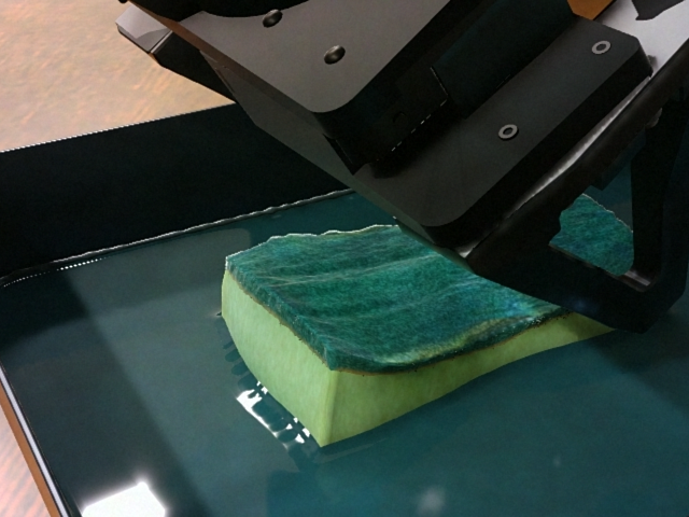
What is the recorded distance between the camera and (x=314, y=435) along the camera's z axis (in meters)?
0.28

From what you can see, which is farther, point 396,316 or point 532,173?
point 396,316

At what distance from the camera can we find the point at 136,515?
0.27 meters

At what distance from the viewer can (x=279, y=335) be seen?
0.955 ft

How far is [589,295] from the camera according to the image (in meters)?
0.25

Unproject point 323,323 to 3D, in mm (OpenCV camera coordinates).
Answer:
(-4, 14, 284)

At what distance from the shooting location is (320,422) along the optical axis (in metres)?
0.28

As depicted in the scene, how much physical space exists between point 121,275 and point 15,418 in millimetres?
99

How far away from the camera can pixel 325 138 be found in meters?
0.22

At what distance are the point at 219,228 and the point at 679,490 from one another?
14.7 cm

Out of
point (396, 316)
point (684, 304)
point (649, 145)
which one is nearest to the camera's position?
point (649, 145)

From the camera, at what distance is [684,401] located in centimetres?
29.5

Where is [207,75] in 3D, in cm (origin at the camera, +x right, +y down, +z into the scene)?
(-3.1, -4.1, 30.2)

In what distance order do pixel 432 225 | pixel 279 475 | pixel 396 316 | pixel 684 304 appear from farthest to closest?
pixel 684 304 → pixel 396 316 → pixel 279 475 → pixel 432 225

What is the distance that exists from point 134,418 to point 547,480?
0.293 ft

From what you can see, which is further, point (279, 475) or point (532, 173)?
point (279, 475)

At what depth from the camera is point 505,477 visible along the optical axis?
10.80 inches

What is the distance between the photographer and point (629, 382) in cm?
30.1

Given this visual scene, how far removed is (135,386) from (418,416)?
0.211 feet

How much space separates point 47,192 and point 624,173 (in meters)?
0.16

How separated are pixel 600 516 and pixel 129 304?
0.423 ft

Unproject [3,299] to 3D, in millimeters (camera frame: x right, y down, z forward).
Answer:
(-84, 10, 334)

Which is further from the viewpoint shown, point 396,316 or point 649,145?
point 396,316
